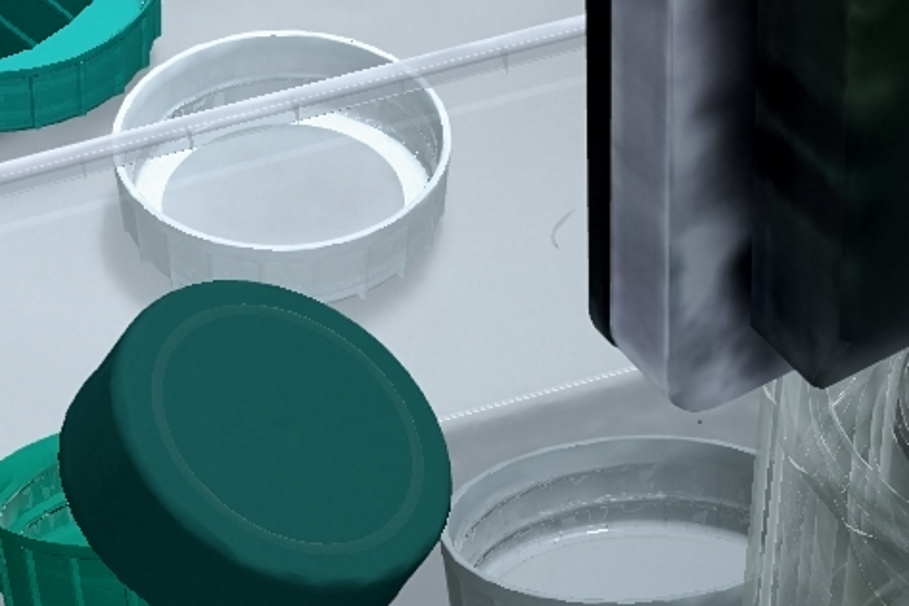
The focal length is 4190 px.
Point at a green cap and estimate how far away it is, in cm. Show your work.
Position in the image: (290, 507)
Edge pixels: (109, 351), (405, 582)
Size in pixels = √((405 - 109)² + (582 - 351)²) = 375 px
Actual size ≈ 3.8 cm
Distance = focal length · actual size / size in pixels = 4190 · 3.8 / 375 = 42.5 cm
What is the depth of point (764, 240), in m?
0.19
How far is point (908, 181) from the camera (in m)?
0.18
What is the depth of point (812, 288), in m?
0.19
